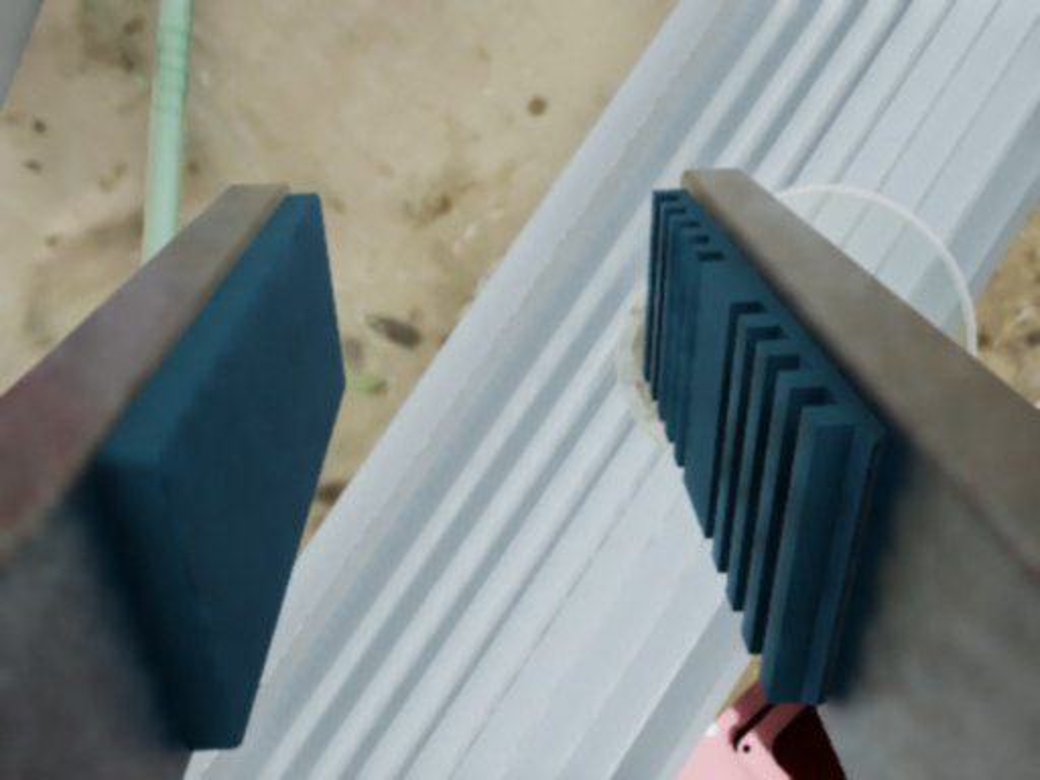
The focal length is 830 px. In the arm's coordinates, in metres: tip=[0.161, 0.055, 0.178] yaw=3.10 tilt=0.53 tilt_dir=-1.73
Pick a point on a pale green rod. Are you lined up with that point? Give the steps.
Pale green rod: at (161, 214)
Spot straight below the gripper: (461, 357)
Gap right in the image ≈ -0.072 m
Gap up in the image ≈ 0.039 m
Image right, in the arm's axes = (cos(yaw), sin(yaw)) = (cos(3.10), sin(3.10)) = (-0.999, 0.042)
Image up, in the arm's axes = (-sin(yaw), cos(yaw)) = (-0.042, -0.999)
Move = gap right × image right + gap up × image up = -0.072 × (-0.999, 0.042) + 0.039 × (-0.042, -0.999) = (0.070, -0.042) m
Target = tip + move = (0.161, 0.055) + (0.070, -0.042) = (0.231, 0.013) m
Length of the move = √(0.070² + (-0.042)²) = 0.082 m
Lined up (within 0.02 m)? 0.082 ≥ 0.02, so no
